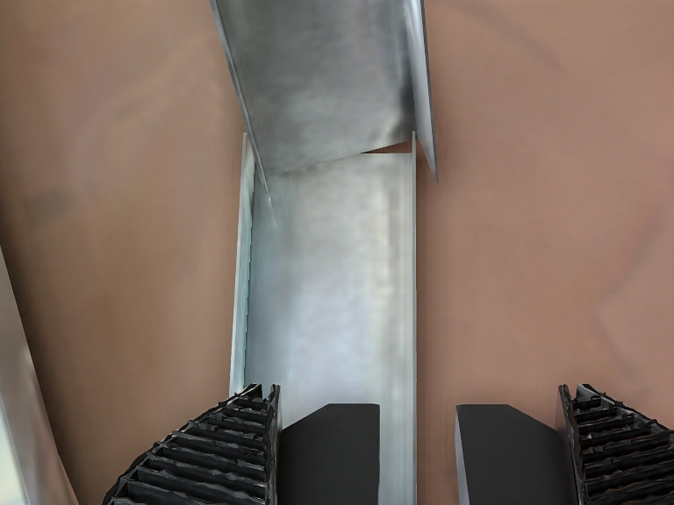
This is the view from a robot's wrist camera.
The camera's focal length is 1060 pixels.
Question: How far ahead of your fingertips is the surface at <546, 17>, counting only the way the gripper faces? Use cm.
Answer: about 8.5 centimeters

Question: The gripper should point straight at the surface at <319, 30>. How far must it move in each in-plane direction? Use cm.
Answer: 1.8 centimeters left; 5.8 centimeters up

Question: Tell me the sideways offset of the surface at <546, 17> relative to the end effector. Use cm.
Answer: 3.0 centimeters right

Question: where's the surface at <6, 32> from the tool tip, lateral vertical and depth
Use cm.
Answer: 8.9 centimeters left; 4.7 centimeters up; 8.1 centimeters forward

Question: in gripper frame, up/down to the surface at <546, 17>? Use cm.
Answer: 5.0 centimeters up

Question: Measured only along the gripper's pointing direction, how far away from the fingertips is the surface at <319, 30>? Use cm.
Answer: about 4.3 centimeters

